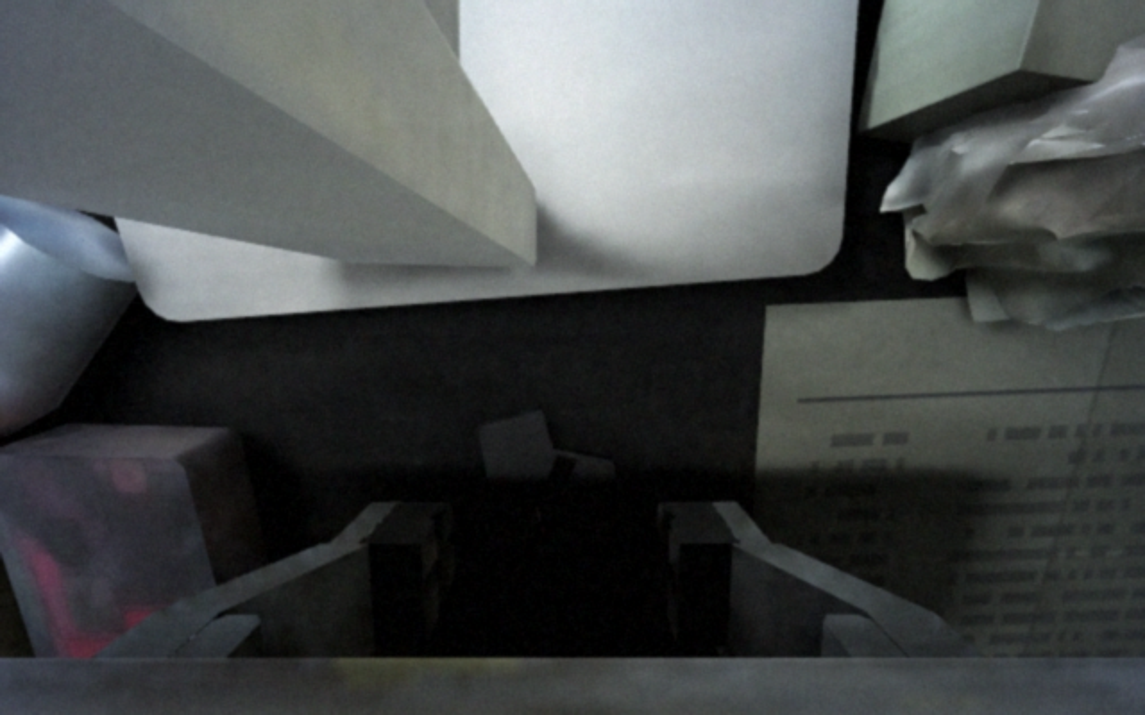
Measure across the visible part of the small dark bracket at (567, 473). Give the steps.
Real span ≈ 2.7 cm
Opposite edges: (490, 488), (613, 465)
Span in pixels = √((613 - 490)² + (488 - 465)²) = 125 px
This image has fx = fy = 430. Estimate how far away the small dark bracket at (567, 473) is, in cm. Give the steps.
Distance = focal length × real span / span in pixels = 430 × 2.7 / 125 = 9.3 cm
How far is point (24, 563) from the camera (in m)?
0.08
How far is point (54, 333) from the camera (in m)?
0.07
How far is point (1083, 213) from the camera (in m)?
0.06
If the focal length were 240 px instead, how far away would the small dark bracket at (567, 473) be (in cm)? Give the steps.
Distance = focal length × real span / span in pixels = 240 × 2.7 / 125 = 5.2 cm
